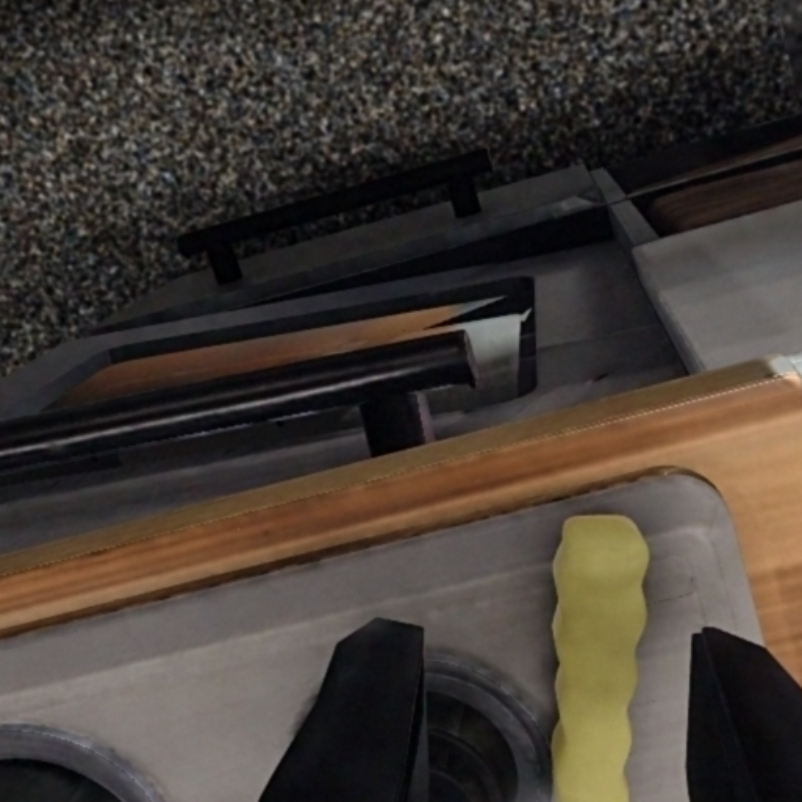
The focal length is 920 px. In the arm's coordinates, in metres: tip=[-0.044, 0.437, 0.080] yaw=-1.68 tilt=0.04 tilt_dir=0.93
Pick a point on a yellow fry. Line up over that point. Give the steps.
Yellow fry: at (601, 594)
Spot straight below the gripper: (553, 576)
Error right in the image: about 0.008 m
Error up in the image: about 0.004 m
Image right, in the arm's axes = (cos(yaw), sin(yaw)) = (cos(-1.68), sin(-1.68)) = (-0.109, -0.994)
Image up, in the arm's axes = (-sin(yaw), cos(yaw)) = (0.994, -0.109)
Move = error right * image right + error up * image up = 0.008 * (-0.109, -0.994) + 0.004 * (0.994, -0.109) = (0.003, -0.008) m
Goal = tip + move = (-0.044, 0.437) + (0.003, -0.008) = (-0.041, 0.429) m
Distance to move = sqrt(0.003^2 + (-0.008)^2) = 0.009 m
Already lined up (within 0.02 m)? 0.009 < 0.02, so yes
